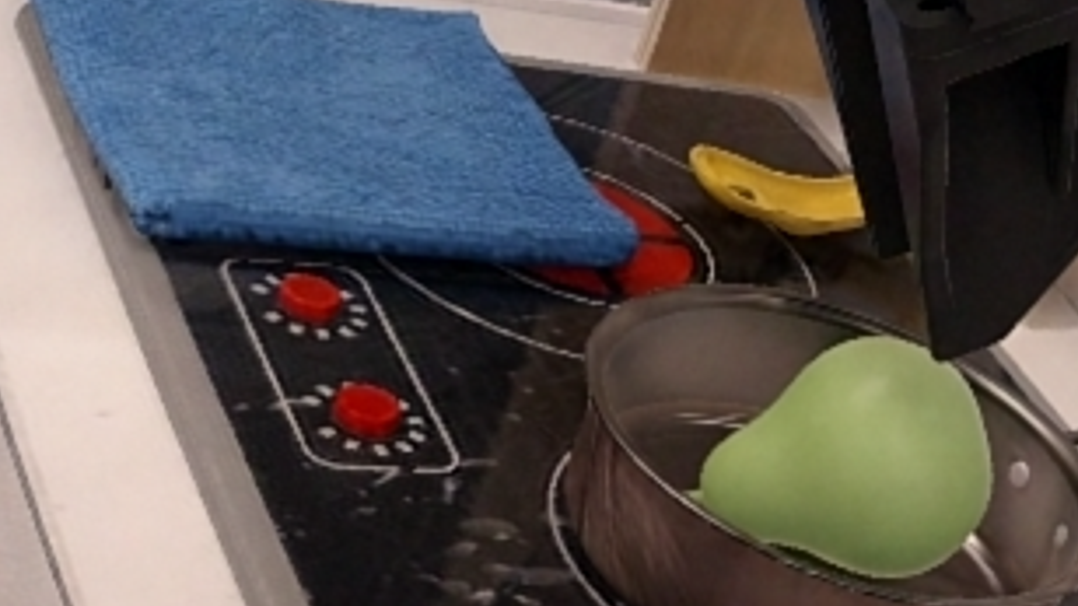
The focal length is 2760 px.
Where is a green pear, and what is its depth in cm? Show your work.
Pixel: (904, 432)
Endpoints: (789, 545), (960, 375)
Apparent size = sqrt((960 - 789)**2 + (545 - 375)**2) = 241 px
Physical size ~ 4.2 cm
Depth = focal length * physical size / apparent size = 2760 * 4.2 / 241 = 48.1 cm
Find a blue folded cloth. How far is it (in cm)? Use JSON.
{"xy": [201, 138], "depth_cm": 54.0}
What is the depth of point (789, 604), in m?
0.440
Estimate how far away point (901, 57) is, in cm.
37.9
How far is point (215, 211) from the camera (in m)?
0.516
